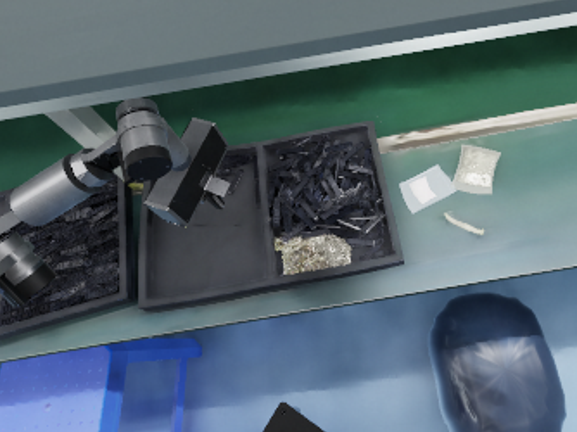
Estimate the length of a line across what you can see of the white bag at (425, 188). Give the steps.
Actual span ≈ 9.8 cm
Edges: (404, 199), (447, 178)
Apparent span = √((447 - 404)² + (199 - 178)²) = 48 px
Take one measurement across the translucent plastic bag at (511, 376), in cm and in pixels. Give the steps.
Actual span ≈ 32.4 cm
Edges: (439, 398), (555, 364)
Apparent span = √((555 - 439)² + (398 - 364)²) = 121 px
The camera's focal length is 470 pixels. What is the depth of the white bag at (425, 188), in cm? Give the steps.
Distance = focal length × actual span / apparent span = 470 × 9.8 / 48 = 96.0 cm
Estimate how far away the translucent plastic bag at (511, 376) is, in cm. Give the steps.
Distance = focal length × actual span / apparent span = 470 × 32.4 / 121 = 125.9 cm
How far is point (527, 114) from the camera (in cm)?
100.2
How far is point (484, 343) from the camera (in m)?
1.24
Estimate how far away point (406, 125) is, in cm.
101.6
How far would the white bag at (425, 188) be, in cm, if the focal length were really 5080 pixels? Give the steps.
Distance = focal length × actual span / apparent span = 5080 × 9.8 / 48 = 1037.2 cm
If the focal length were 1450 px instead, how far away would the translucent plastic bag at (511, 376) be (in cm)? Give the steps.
Distance = focal length × actual span / apparent span = 1450 × 32.4 / 121 = 388.3 cm
